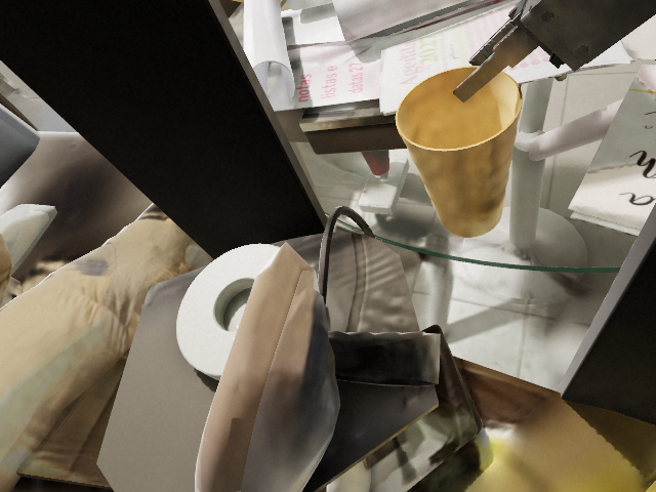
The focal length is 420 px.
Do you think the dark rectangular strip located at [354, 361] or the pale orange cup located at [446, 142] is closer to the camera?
the dark rectangular strip

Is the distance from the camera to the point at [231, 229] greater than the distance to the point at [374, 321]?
yes

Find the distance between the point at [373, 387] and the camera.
roughly 7 inches

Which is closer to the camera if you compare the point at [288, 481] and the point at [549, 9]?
the point at [288, 481]

